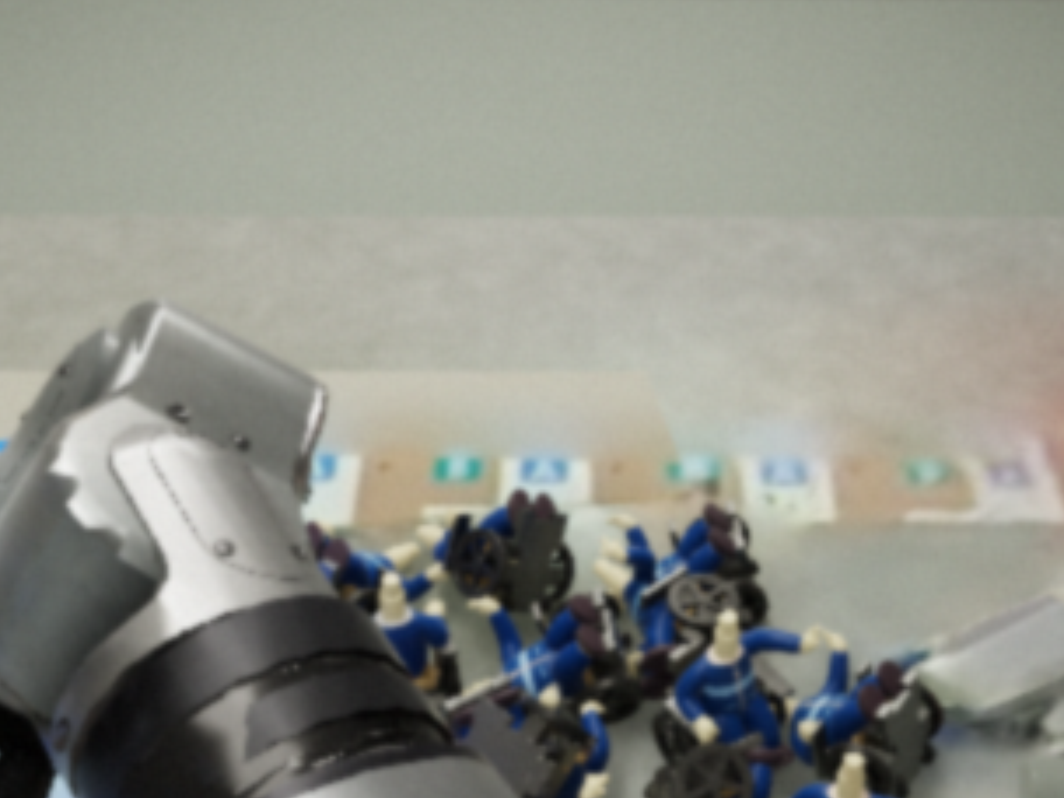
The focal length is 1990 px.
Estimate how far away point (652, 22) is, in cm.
111.2
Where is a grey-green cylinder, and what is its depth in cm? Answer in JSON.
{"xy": [1051, 789], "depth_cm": 66.0}
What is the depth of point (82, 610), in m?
0.360
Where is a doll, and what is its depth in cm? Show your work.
Pixel: (838, 715)
Edges: (809, 697), (934, 760)
Apparent size = √((934 - 809)² + (760 - 697)²) = 140 px
Physical size ≈ 4.8 cm
Depth = focal length × physical size / apparent size = 1990 × 4.8 / 140 = 68.2 cm
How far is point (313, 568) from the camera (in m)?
0.373
